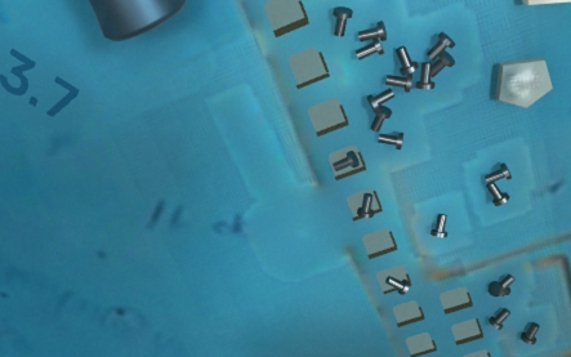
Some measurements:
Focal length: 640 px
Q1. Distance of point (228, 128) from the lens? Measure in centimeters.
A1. About 10.0 cm from the camera.

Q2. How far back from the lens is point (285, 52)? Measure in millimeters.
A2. 95 mm.

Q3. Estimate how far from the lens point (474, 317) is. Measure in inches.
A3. The camera is 4.8 in from point (474, 317).

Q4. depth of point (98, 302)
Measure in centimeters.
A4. About 11.6 cm.

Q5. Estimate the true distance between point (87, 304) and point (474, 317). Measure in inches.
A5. I get 2.8 in.

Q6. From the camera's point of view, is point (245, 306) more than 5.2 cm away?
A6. yep

